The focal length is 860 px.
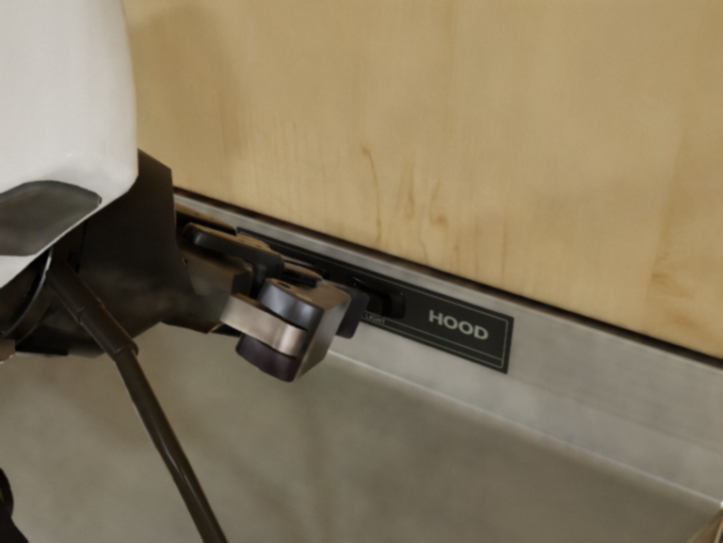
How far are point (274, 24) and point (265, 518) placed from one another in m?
0.21

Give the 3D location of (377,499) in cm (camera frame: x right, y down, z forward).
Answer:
(0.7, 10.0, 37.9)

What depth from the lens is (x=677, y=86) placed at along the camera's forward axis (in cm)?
28.3

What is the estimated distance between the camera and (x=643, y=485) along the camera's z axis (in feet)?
1.18

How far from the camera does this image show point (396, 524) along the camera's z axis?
371 mm

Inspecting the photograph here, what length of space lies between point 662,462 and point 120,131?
26.8cm

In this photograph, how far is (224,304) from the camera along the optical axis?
27.5 centimetres

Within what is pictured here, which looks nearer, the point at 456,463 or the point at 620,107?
the point at 620,107

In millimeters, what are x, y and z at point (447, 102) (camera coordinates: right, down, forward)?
(33, -65, 331)

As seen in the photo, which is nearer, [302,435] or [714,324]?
[714,324]

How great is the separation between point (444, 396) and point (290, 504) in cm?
8.6

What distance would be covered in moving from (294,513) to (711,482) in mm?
176

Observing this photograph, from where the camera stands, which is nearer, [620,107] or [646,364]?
[620,107]

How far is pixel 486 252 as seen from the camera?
0.35 meters

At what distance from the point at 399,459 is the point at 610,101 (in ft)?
0.60

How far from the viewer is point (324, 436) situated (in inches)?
15.84

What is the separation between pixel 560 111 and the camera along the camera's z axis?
1.012 ft

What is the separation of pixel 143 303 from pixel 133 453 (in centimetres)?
18.5

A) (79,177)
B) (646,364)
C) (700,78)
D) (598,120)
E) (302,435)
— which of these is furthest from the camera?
(302,435)

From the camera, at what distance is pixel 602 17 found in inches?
11.22

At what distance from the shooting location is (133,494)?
0.41 metres

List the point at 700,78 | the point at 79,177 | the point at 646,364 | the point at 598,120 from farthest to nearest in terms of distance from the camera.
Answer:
the point at 646,364 → the point at 598,120 → the point at 700,78 → the point at 79,177

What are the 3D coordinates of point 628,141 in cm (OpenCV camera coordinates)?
(9.3, -4.5, 30.1)
